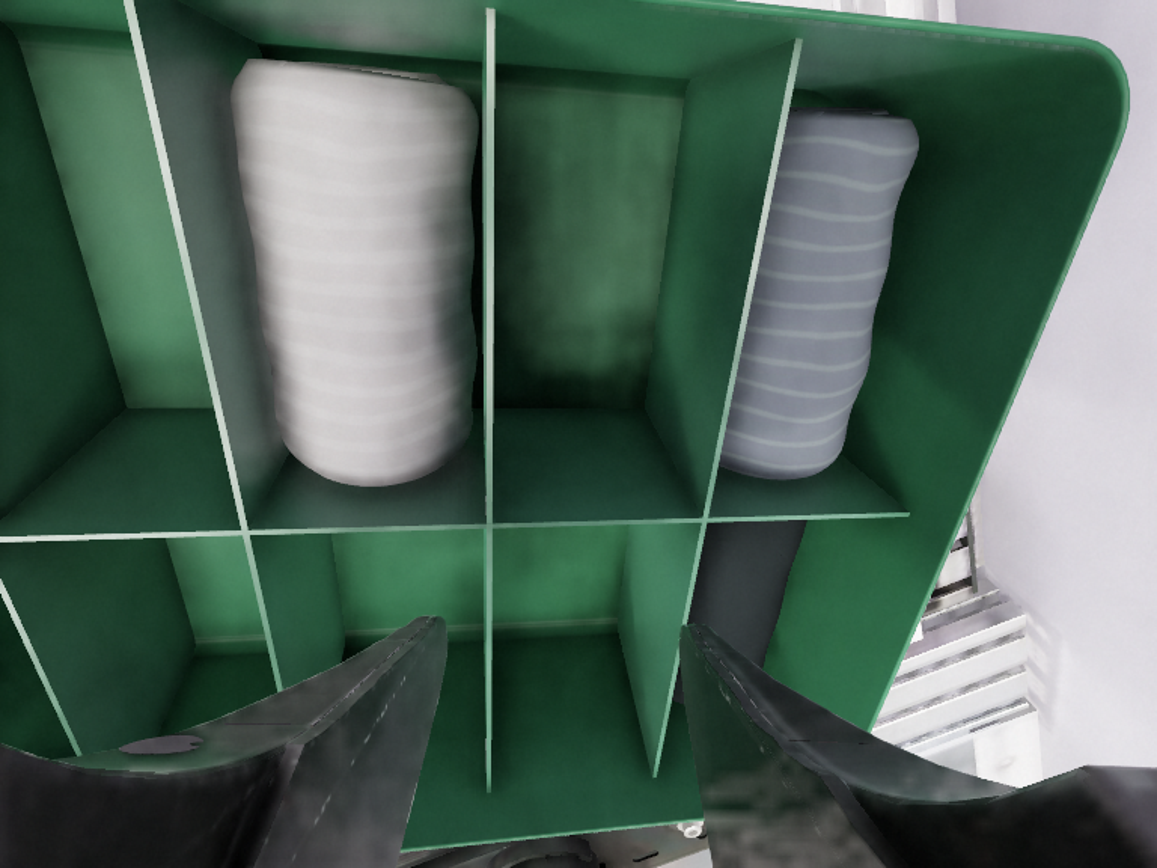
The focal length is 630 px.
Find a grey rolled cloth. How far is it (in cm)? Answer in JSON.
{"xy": [375, 184], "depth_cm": 13.8}
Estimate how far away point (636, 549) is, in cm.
25.0
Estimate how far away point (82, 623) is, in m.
0.186
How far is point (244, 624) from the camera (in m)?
0.258
